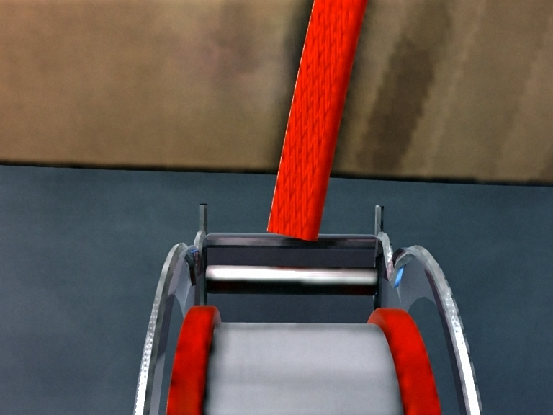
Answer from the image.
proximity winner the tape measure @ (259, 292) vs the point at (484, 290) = the tape measure @ (259, 292)
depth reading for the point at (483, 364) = 0.255 m
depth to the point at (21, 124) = 0.120 m
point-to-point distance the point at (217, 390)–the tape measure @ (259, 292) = 0.034 m
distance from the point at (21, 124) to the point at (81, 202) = 0.130 m
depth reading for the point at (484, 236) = 0.251 m
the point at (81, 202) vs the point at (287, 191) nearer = the point at (287, 191)
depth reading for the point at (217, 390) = 0.063 m
